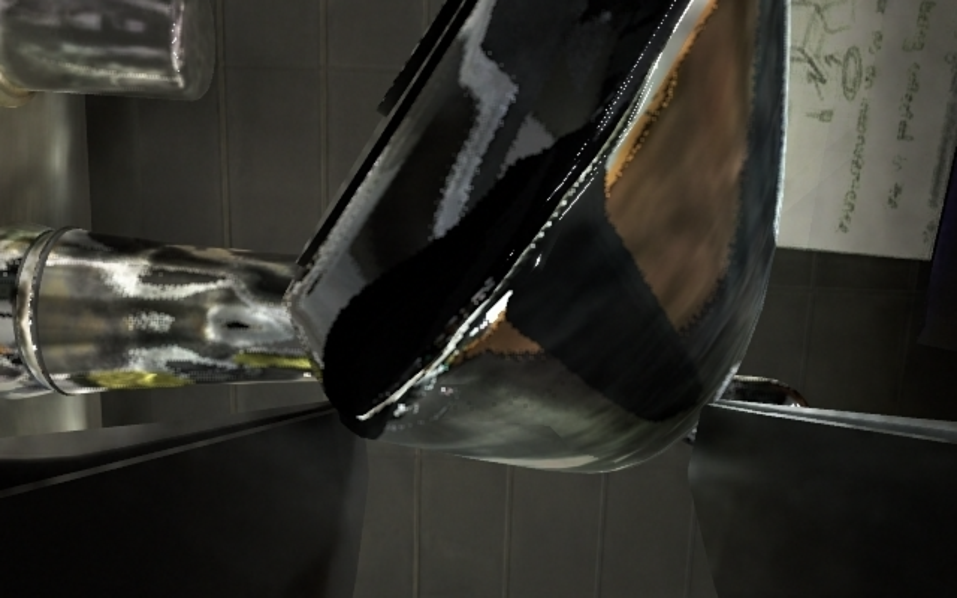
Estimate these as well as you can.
Operator: How big is the gap between the gripper tips and point (776, 338)? Reply in plain English.
Robot: I'd put it at 37.6 centimeters.
Operator: How big is the gap between the gripper tips and point (63, 184)? Reply in plain English.
Robot: I'd put it at 30.6 centimeters.
Operator: How big is the gap between the gripper tips and point (474, 513)? Reply in plain English.
Robot: I'd put it at 38.4 centimeters.
